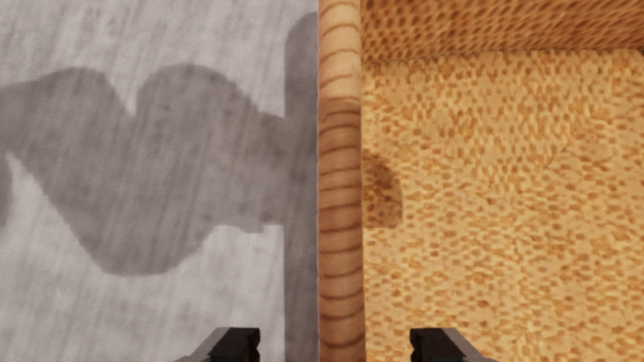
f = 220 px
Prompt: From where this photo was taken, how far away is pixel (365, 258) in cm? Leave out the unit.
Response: 17.1

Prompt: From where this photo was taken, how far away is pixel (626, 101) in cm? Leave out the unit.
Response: 16.9

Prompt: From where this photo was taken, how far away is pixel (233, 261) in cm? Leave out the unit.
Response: 18.5

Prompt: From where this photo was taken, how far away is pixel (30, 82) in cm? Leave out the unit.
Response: 21.6

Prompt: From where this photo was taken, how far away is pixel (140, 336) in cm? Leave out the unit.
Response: 18.4

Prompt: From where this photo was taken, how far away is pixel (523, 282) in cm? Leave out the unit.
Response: 16.1

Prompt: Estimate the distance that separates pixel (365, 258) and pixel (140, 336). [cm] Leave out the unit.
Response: 20.1

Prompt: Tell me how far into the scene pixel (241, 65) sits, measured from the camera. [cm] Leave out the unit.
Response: 20.4

